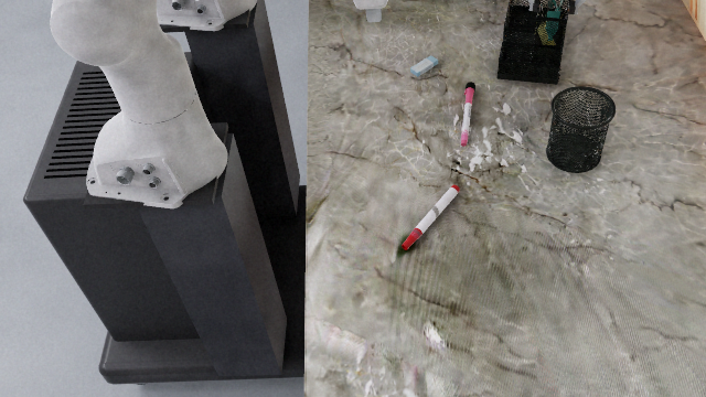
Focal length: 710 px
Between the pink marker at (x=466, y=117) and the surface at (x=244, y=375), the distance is 782 mm.
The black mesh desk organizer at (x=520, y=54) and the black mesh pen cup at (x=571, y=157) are 283 mm apart.
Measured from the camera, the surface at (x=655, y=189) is 1041 mm away.
